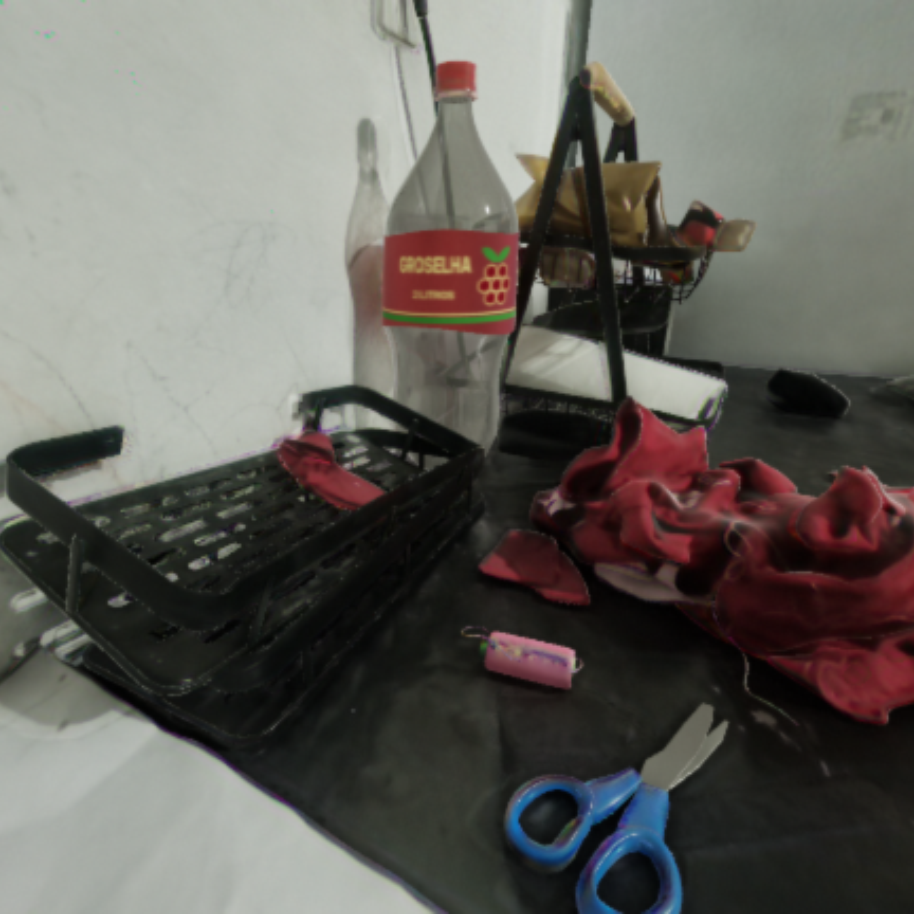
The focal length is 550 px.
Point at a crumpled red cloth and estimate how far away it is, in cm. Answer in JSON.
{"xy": [906, 572], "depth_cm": 25.7}
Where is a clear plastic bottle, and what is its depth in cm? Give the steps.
Location: (466, 246)
Endpoints: (382, 272), (518, 278)
Apparent size = sqrt((518 - 382)^2 + (278 - 272)^2) = 136 px
True size ≈ 11.6 cm
Depth = focal length * true size / apparent size = 550 * 11.6 / 136 = 46.9 cm
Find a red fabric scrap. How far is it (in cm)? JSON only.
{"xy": [341, 487], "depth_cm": 39.8}
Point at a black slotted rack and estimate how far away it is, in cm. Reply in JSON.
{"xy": [257, 678], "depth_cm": 24.0}
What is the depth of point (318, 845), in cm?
20.4
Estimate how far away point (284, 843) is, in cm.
20.4
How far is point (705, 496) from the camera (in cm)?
39.2
